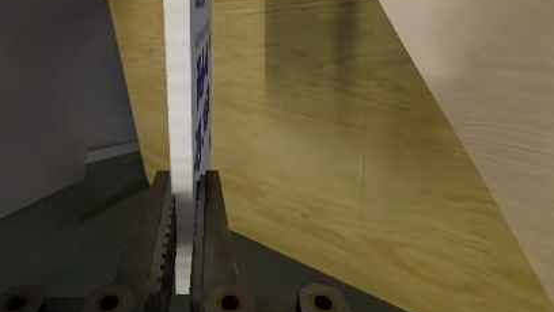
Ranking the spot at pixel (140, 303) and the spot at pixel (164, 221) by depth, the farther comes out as the spot at pixel (164, 221).
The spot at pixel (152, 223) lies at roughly 4 inches from the camera.
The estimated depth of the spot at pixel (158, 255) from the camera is 4 inches.
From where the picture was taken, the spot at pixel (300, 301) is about 3 inches away.
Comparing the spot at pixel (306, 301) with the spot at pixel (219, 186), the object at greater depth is the spot at pixel (219, 186).
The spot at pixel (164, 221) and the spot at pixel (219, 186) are 1 inch apart.
